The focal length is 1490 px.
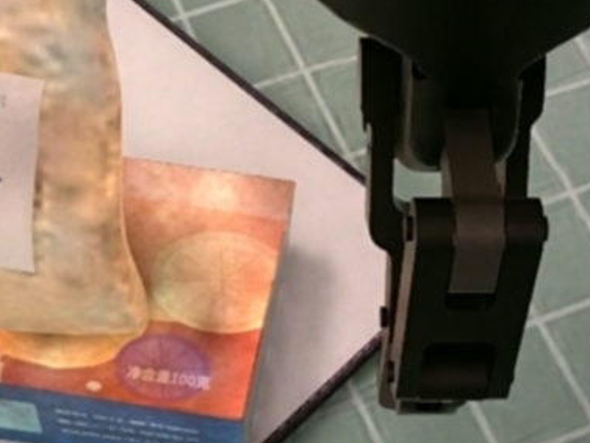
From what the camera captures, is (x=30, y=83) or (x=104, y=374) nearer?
(x=30, y=83)

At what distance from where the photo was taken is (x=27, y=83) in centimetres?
45.1

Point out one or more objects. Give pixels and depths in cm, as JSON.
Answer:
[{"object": "beige food bag", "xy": [7, 163], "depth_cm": 46.1}]

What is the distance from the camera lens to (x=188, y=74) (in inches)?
24.50

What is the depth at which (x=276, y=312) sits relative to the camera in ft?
1.85

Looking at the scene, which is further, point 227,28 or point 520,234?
point 227,28

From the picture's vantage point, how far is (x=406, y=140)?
30.4 centimetres

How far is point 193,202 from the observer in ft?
1.75

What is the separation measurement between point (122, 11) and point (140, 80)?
3.8 centimetres

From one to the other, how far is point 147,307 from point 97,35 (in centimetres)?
10.8

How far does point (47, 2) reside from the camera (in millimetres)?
442

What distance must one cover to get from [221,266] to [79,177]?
0.07 meters

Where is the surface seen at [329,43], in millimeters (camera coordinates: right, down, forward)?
(15, -77, 641)

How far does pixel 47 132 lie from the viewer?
1.501ft

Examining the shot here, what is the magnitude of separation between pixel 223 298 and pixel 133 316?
32 millimetres

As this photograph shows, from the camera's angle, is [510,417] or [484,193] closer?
[484,193]

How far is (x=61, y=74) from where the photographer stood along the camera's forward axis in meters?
0.45

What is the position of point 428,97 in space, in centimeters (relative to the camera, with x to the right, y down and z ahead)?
(2.6, -2.4, 29.0)
